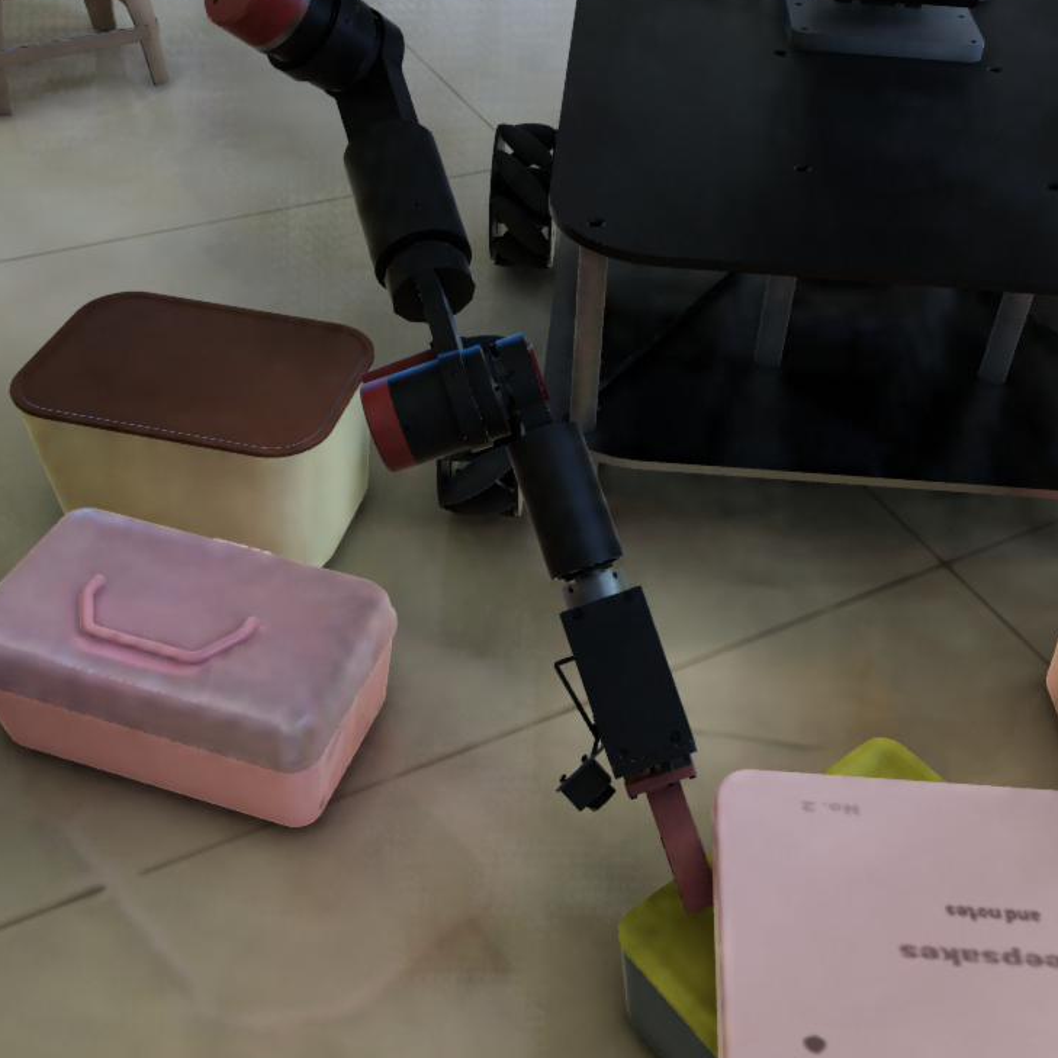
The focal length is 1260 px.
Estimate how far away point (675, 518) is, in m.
1.097
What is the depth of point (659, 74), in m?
1.048
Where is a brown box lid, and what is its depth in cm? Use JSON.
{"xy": [225, 380], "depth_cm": 96.8}
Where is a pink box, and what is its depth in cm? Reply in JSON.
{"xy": [266, 732], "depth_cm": 76.7}
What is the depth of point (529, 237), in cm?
129.2
